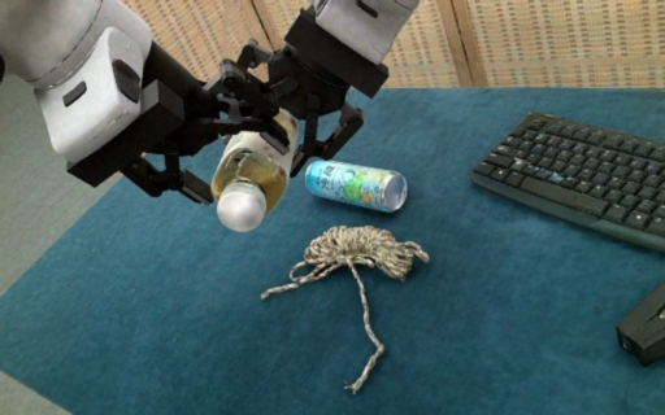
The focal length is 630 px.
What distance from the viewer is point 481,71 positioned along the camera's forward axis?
4.340 feet

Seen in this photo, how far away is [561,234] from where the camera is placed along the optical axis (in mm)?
736

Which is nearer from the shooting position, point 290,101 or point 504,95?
point 290,101

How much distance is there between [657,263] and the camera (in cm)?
65.8

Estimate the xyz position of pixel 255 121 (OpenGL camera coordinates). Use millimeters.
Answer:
(-66, 73, -537)

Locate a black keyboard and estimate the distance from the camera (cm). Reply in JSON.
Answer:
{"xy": [581, 186], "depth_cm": 75.3}

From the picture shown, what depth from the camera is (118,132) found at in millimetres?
423

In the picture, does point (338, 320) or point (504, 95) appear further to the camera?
point (504, 95)

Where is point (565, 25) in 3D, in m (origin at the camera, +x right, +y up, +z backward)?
(0.429, 0.336, -1.165)

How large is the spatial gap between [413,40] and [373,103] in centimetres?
31.3

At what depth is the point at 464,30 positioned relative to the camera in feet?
4.176

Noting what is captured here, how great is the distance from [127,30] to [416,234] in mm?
485

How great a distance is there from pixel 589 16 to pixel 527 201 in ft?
1.757

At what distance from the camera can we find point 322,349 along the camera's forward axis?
741 millimetres

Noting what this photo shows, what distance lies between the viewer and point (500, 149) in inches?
33.81

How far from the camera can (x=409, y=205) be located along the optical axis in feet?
2.867

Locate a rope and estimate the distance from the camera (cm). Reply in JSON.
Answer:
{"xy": [376, 249], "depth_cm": 78.4}

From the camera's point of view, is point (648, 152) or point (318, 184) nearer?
point (648, 152)

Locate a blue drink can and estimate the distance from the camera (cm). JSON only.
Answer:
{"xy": [381, 188], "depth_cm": 84.2}

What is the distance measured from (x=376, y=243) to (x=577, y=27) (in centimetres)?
65.8
